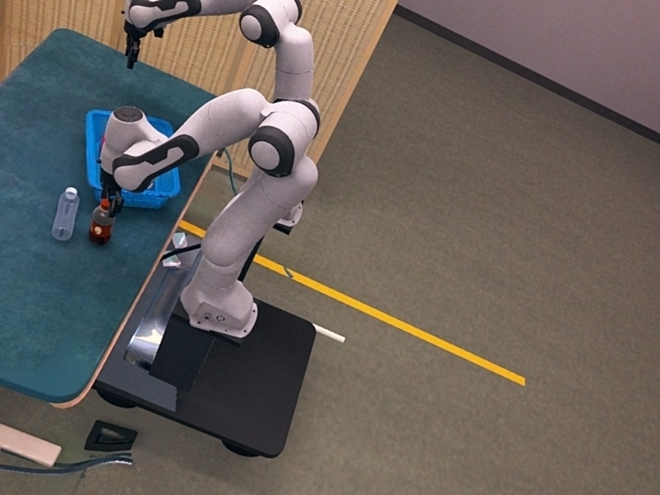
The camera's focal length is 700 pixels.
Checking: how far is the surface at (245, 193) from my camera right now (m)? Roughly is fine.
Answer:
1.7
Checking: how far is the cola bottle at (100, 224) from my camera right now (m)? Roughly is fine.
Answer:
1.9
Checking: how far is the clear water bottle at (68, 202) from my camera right now (m)? Roughly is fine.
Answer:
2.0
